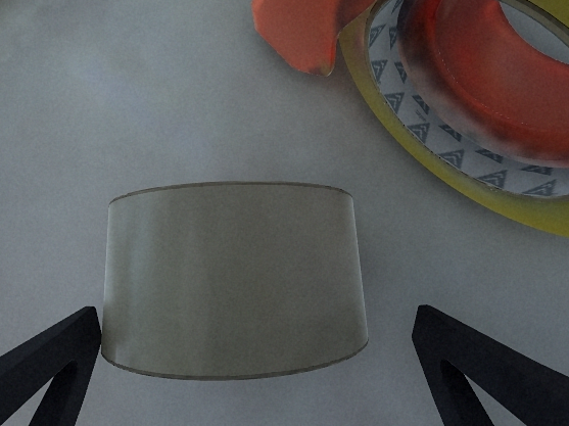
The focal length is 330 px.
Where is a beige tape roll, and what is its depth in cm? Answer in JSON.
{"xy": [243, 250], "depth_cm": 7.8}
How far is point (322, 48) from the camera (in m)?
0.13
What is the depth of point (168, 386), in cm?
15.8
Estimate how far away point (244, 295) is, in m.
0.08
